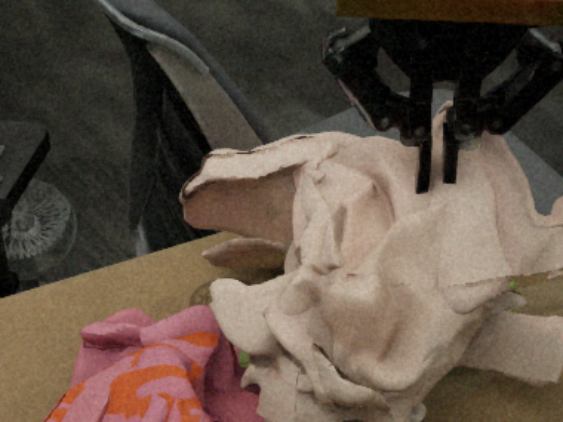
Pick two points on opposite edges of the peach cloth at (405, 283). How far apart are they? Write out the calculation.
Actual size: about 15.7 cm
Endpoints: (374, 136), (428, 392)
Size in pixels = sqrt((428 - 374)^2 + (392 - 136)^2) = 262 px
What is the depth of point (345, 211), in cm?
76.3
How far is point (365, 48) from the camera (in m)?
0.71
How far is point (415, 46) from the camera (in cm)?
69.8
